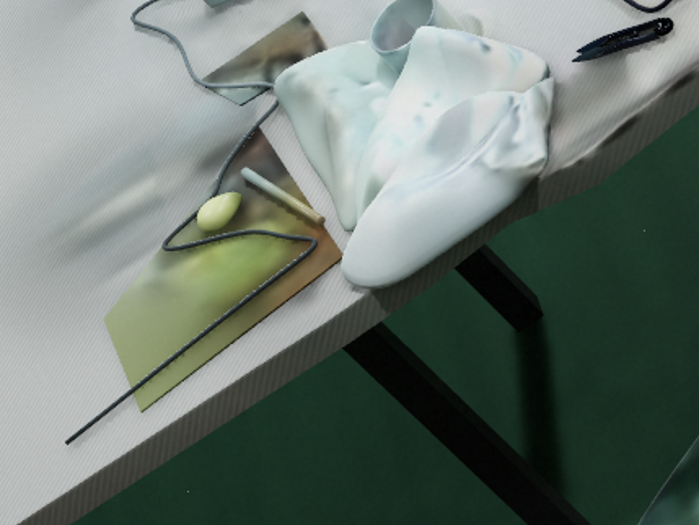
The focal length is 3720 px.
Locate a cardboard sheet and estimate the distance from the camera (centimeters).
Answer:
(184,305), 383.9 centimeters

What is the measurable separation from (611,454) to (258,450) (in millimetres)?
583

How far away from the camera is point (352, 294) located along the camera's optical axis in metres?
3.69

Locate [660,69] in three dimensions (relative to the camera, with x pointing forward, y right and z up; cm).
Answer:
(361.0, 30.0, 18.6)

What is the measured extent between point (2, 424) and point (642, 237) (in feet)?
3.38

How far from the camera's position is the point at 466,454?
407.9 cm

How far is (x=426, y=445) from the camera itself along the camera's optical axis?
4628 millimetres

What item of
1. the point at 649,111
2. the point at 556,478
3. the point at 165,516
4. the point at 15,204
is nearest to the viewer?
the point at 649,111

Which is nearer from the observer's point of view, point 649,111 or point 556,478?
point 649,111

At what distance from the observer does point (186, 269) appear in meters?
3.87

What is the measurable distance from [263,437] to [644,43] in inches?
52.13

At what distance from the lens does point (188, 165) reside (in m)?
3.99

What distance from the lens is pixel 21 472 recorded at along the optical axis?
3846mm

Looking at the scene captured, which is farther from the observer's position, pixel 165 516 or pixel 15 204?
pixel 165 516

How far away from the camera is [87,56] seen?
422.9cm

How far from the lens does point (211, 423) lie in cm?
376.1

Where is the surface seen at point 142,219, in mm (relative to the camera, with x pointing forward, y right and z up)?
(3979, -222, 46)

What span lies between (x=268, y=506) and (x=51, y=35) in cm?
76.3
